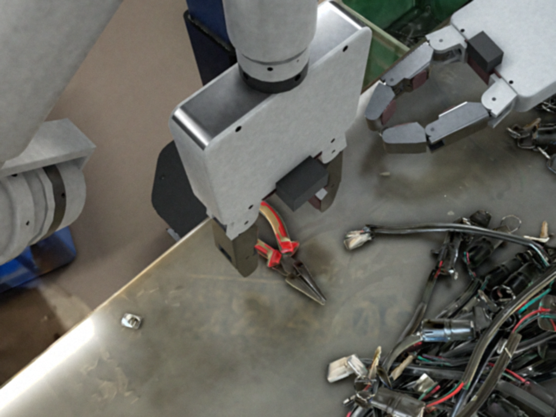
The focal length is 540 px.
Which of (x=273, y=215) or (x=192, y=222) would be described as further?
(x=192, y=222)

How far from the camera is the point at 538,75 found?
2.101ft

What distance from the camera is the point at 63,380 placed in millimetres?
625

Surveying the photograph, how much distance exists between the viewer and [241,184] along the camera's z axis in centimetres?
40.4

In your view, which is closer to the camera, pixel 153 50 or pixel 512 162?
pixel 512 162

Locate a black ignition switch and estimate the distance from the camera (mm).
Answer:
(492, 380), 515 mm

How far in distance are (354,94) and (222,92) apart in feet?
0.430

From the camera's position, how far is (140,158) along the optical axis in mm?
1728

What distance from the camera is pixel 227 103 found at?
34.5cm

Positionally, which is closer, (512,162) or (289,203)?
(289,203)

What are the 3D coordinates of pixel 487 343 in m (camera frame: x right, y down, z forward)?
(0.208, 0.134, 0.531)

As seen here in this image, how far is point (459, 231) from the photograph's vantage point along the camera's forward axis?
65.4 cm

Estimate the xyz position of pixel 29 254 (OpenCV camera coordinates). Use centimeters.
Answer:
(-66.8, 12.3, 144.0)

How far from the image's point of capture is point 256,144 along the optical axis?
374 mm

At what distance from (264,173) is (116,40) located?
1.774 meters

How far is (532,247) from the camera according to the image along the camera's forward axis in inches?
24.26

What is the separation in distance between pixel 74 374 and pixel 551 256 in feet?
1.905

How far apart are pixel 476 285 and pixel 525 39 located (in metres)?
0.309
